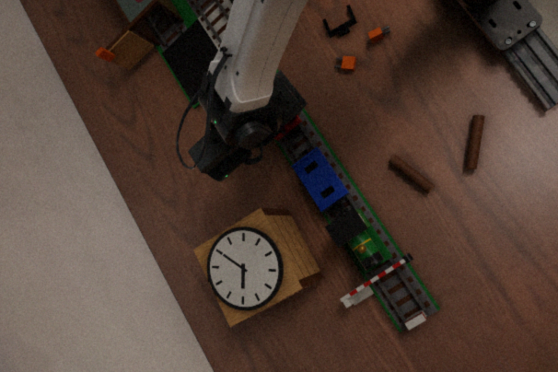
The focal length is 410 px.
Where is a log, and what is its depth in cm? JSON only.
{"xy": [417, 180], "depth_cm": 67.0}
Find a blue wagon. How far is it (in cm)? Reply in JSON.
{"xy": [322, 180], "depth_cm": 68.8}
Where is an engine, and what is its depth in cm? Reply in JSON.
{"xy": [354, 230], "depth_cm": 62.9}
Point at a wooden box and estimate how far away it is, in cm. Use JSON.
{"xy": [303, 270], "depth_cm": 66.7}
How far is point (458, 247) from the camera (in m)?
0.667
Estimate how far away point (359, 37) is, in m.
0.720
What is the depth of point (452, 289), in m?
0.669
